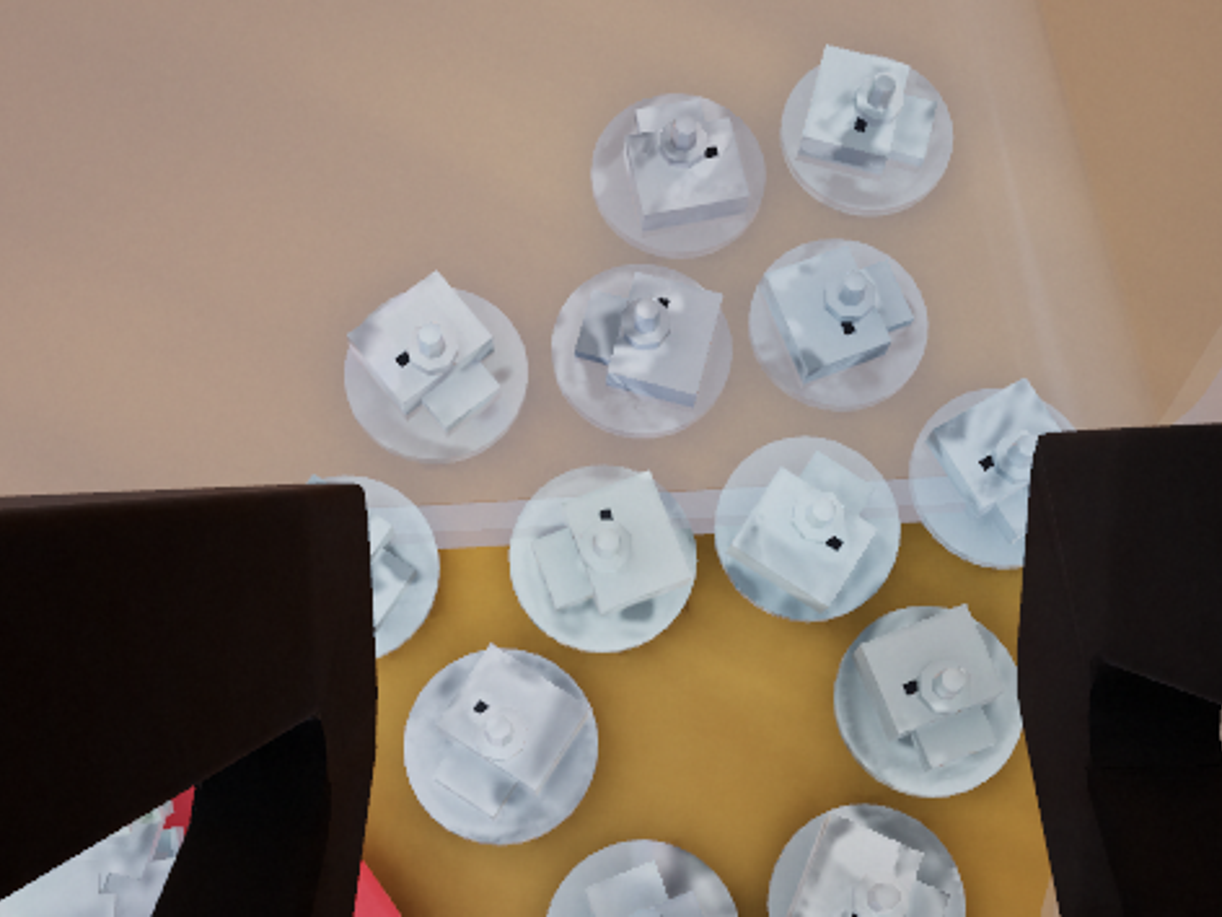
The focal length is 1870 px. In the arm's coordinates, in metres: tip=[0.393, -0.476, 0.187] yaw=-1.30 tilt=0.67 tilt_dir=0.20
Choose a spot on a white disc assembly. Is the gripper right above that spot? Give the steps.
White disc assembly: at (482, 744)
Going straight down, the gripper lands at: (591, 894)
Error right in the picture ≈ -0.018 m
Error up in the picture ≈ 0.023 m
Picture right, in the arm's axes = (cos(yaw), sin(yaw)) = (cos(-1.30), sin(-1.30)) = (0.267, -0.964)
Picture up, in the arm's axes = (-sin(yaw), cos(yaw)) = (0.964, 0.267)
Move = error right × picture right + error up × picture up = -0.018 × (0.267, -0.964) + 0.023 × (0.964, 0.267) = (0.017, 0.023) m
New position = tip + move = (0.393, -0.476) + (0.017, 0.023) = (0.410, -0.453) m
Length of the move = √(0.017² + 0.023²) = 0.029 m
Lined up (within 0.02 m)? 0.029 ≥ 0.02, so no
